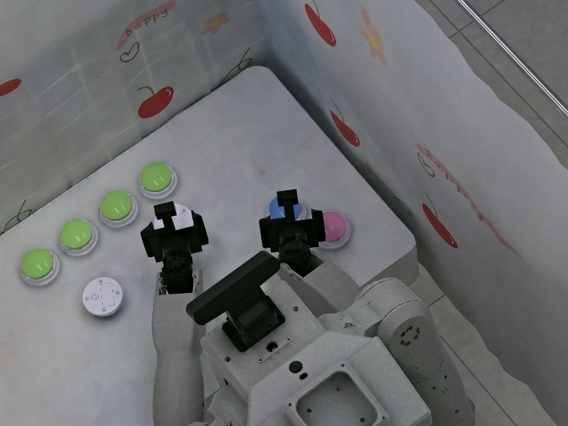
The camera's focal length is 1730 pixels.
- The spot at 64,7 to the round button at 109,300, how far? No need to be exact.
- Looks like 2 feet.
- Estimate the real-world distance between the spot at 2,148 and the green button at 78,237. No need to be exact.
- My estimate is 1 foot.
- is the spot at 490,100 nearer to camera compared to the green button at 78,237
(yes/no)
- yes
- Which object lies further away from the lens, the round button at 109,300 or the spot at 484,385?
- The spot at 484,385 is the more distant one.
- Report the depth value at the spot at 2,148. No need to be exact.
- Somewhere near 12 feet.
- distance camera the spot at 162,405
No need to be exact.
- I'd say 11 feet.
